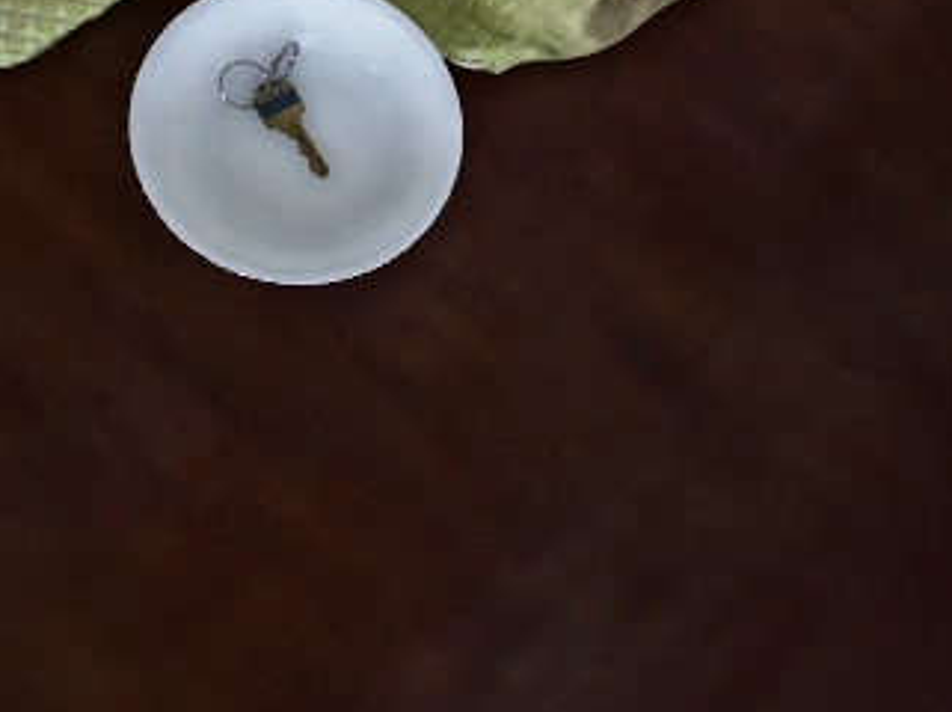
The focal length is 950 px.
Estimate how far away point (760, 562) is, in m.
0.460
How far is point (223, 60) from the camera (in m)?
0.424
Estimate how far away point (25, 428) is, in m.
0.399
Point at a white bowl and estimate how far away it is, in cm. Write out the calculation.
Location: (217, 209)
Edges: (180, 14), (412, 246)
Size in pixels = sqrt((412 - 180)**2 + (246 - 14)**2) = 328 px
Actual size ~ 13.7 cm
Depth = focal length * actual size / size in pixels = 950 * 13.7 / 328 = 39.7 cm
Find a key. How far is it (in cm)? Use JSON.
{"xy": [280, 105], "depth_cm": 43.2}
